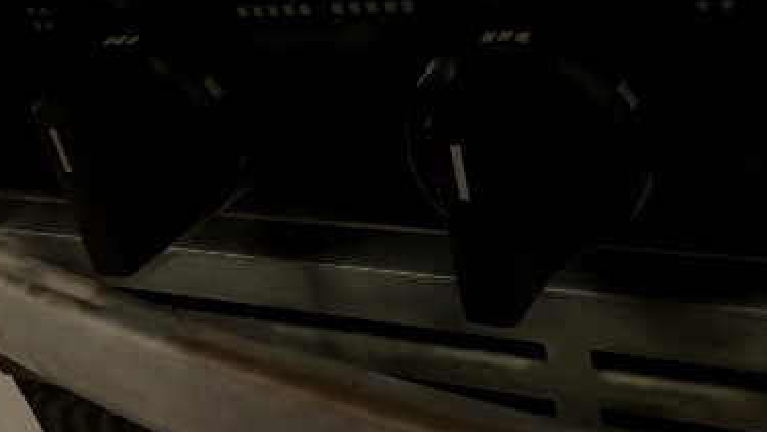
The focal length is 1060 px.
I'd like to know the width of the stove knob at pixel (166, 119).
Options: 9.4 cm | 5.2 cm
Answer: 5.2 cm
